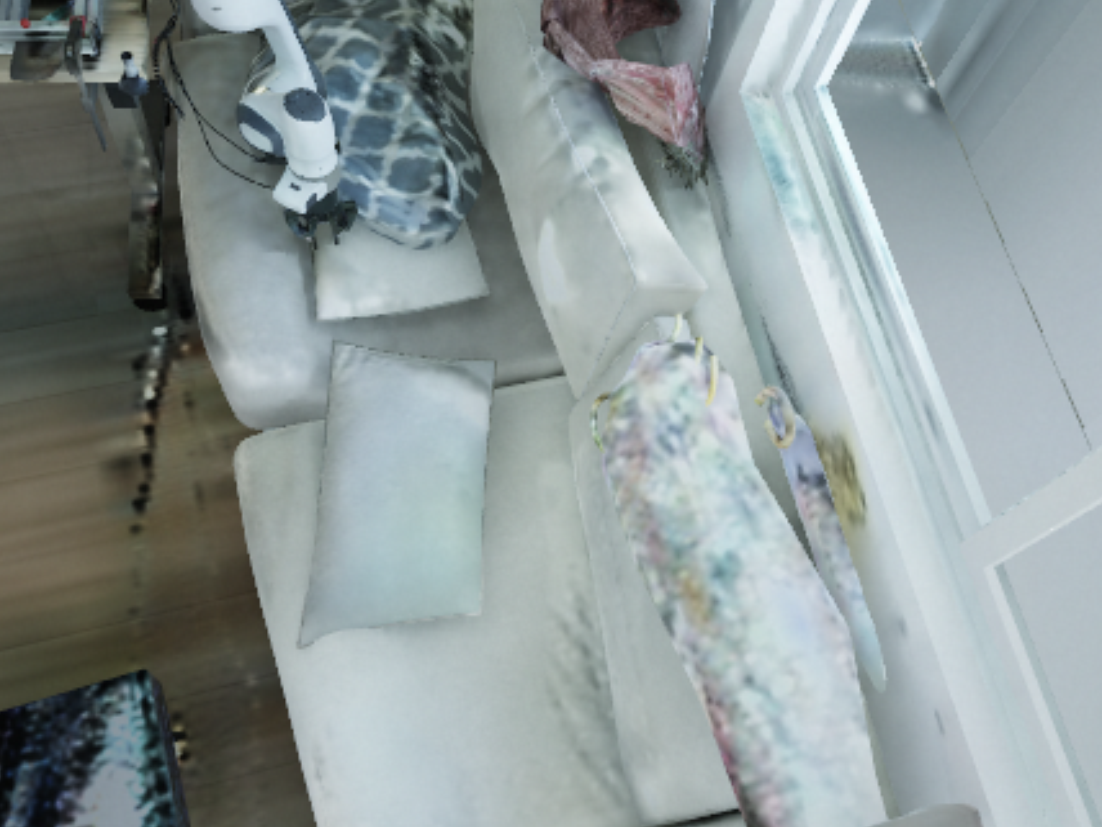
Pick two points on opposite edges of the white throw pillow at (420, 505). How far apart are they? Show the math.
Real span ≈ 29.9 cm
Edge pixels: (319, 494), (483, 513)
Apparent span = √((483 - 319)² + (513 - 494)²) = 165 px
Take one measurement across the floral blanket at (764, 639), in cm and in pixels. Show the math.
Real span ≈ 28.8 cm
Edge pixels: (682, 667), (867, 605)
Apparent span = √((867 - 682)² + (667 - 605)²) = 195 px
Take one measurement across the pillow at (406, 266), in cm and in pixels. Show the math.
Real span ≈ 33.1 cm
Edge pixels: (314, 274), (480, 261)
Apparent span = √((480 - 314)² + (274 - 261)²) = 167 px
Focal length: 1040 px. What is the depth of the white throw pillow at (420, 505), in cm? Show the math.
Distance = focal length × real span / apparent span = 1040 × 29.9 / 165 = 188.5 cm
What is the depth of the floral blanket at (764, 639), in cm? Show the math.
Distance = focal length × real span / apparent span = 1040 × 28.8 / 195 = 153.6 cm
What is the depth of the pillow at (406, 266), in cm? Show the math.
Distance = focal length × real span / apparent span = 1040 × 33.1 / 167 = 206.1 cm
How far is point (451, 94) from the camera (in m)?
2.192
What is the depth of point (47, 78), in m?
1.733
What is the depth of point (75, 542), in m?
2.269
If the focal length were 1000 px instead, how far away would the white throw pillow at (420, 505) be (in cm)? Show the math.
Distance = focal length × real span / apparent span = 1000 × 29.9 / 165 = 181.2 cm
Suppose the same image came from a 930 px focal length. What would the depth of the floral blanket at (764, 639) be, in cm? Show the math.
Distance = focal length × real span / apparent span = 930 × 28.8 / 195 = 137.4 cm
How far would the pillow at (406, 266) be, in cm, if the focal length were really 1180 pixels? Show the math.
Distance = focal length × real span / apparent span = 1180 × 33.1 / 167 = 233.9 cm
